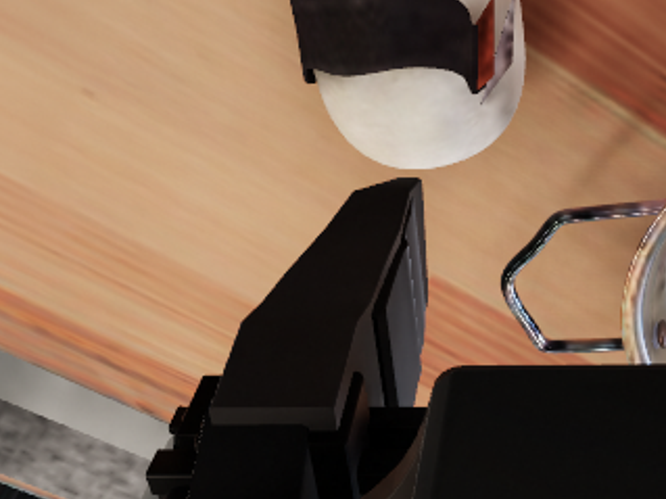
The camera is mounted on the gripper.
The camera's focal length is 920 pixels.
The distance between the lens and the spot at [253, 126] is 199 mm.
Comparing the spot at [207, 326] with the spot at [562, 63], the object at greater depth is the spot at [207, 326].
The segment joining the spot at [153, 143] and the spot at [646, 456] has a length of 159 mm.
